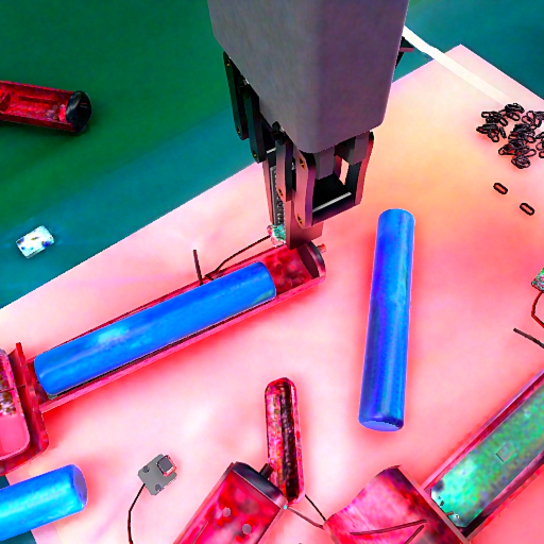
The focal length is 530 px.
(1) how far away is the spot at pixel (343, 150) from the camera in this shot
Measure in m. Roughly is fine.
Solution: 0.23
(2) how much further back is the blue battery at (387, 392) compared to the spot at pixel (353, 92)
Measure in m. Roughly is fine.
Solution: 0.09
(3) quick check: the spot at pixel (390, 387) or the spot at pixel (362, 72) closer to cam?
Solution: spot at pixel (362, 72)
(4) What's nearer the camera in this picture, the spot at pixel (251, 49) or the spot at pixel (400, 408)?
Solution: spot at pixel (251, 49)
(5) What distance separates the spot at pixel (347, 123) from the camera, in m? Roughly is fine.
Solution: 0.20
